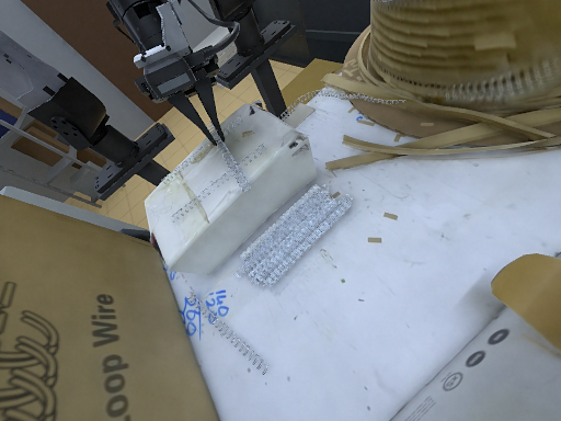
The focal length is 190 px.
ok so the curved paper strip @ (333,81) and the stained white box @ (227,228), which one is further away from the camera in this shot
The curved paper strip.
I want to know how far the flat paper strip @ (442,141) is from the camera. Measure in cm.
28.1 centimetres.
In terms of distance from the camera, does the surface at (533,414) exceed the surface at (529,59)? (yes/no)
No.
Between the flat paper strip @ (442,141) and the curved paper strip @ (333,81), what's the distance (cm)?
27.0 centimetres.
What's the camera depth reading for the surface at (243,228) (cm)?
31.0 centimetres.
